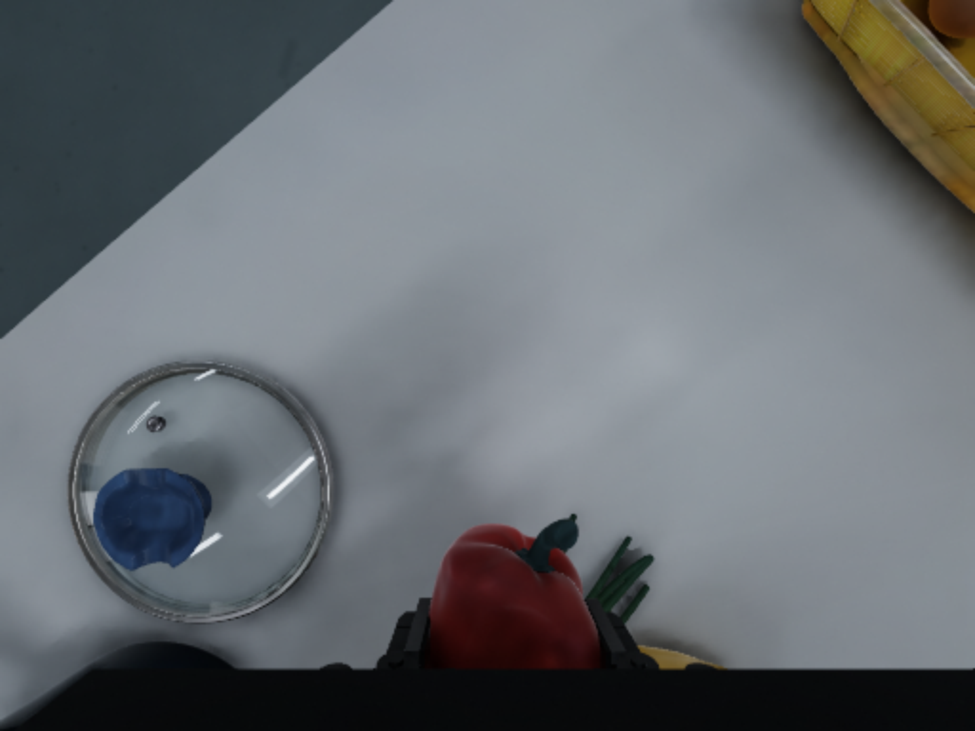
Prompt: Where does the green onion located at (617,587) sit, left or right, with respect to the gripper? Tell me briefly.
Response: I'd say right.

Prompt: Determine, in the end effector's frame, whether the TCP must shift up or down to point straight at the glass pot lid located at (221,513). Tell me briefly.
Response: The gripper should go up.

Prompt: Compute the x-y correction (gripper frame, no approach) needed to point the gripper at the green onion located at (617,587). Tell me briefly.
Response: Go 7.6 centimeters to the right and 4.0 centimeters down.

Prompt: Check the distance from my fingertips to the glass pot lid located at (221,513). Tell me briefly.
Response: approx 20.1 centimeters

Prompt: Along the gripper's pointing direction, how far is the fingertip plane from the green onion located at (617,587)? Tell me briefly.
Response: It's 11.2 centimeters.

